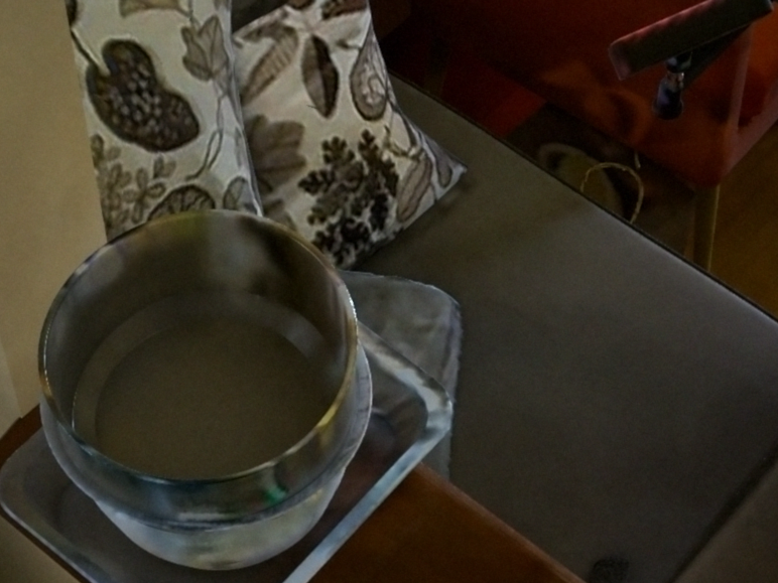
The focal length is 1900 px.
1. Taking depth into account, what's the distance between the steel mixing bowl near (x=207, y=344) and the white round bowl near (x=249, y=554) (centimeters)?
About 18 centimeters apart.
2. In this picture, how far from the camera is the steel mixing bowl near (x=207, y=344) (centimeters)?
155 centimeters or so.
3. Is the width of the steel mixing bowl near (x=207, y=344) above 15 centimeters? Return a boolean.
True
